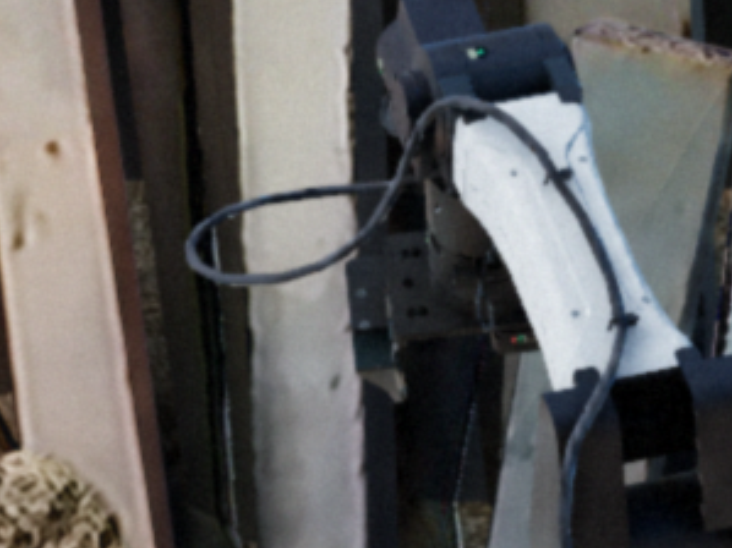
Point (414, 258) is less than 300 centimetres from camera, true?
A: No
B: Yes
-> B
camera to point (25, 240) distance pls
A: 264 centimetres
B: 173 centimetres
-> A
depth of point (86, 436) relative to point (515, 248), how much more
A: 111 centimetres
B: 228 centimetres
-> A
How far back from the lens is point (363, 519)?
A: 181 centimetres
B: 84 centimetres
C: 123 centimetres
D: 266 centimetres
-> D
Estimate the camera's range to point (598, 187).
A: 156 centimetres
B: 279 centimetres
-> A
